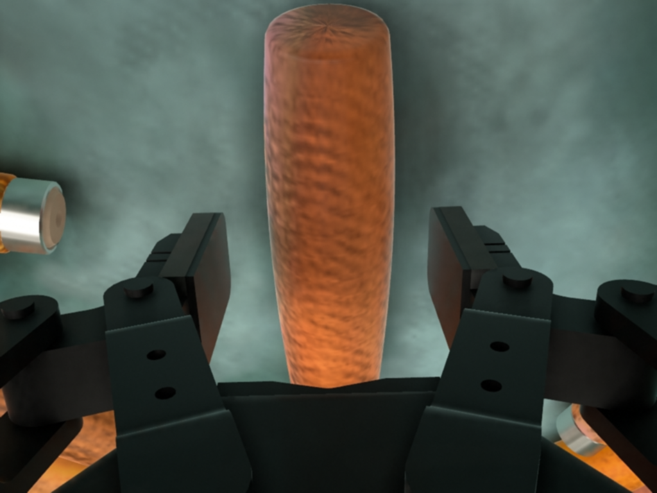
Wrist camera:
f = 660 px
Query: Checking: how far is the wooden handle at pixel (332, 253) from my camera right now? Give it in mm. Reply in plain English.
Result: Roughly 144 millimetres from the viewpoint.
Query: how far between the wooden handle at pixel (332, 253) and the spot at (412, 230)
Give it in mm. Reply in plain English.
Result: Somewhere around 43 millimetres.
Query: Please tell me the depth of the spot at (554, 291) as seen from the camera. Give it in mm. Reply in plain English.
Result: 200 millimetres, roughly.
Query: Need depth of the spot at (92, 259) from the camera. Give it in mm. Reply in plain English.
Result: It's 183 millimetres away.
